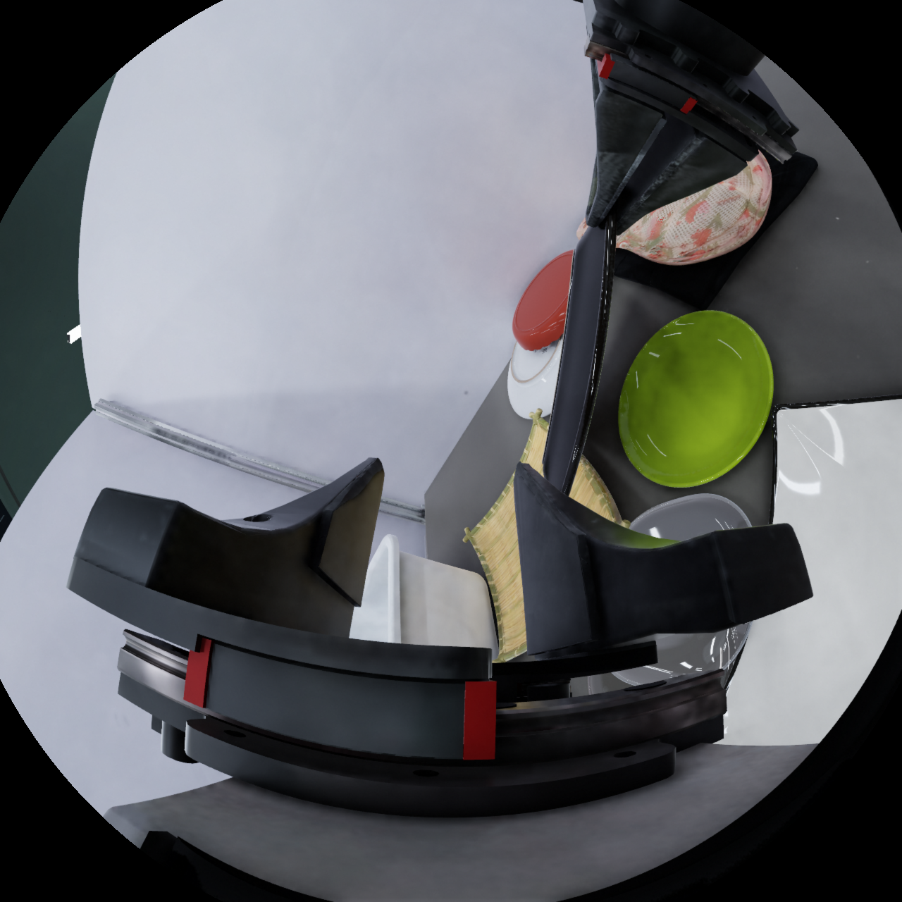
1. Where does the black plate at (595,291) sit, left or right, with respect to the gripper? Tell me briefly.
Easy: right.
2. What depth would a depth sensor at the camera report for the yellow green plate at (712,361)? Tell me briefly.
22.2cm from the camera.
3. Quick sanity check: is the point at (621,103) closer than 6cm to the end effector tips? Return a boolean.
False
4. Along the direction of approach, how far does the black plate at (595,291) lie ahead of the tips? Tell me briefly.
Looks like 6.7cm.
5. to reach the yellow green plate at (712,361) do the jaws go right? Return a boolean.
True
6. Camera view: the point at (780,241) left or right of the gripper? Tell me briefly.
That's right.
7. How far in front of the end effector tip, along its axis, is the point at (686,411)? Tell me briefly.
That'd be 9.1cm.
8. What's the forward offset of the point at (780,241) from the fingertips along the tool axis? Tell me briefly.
About 16.2cm along the axis.
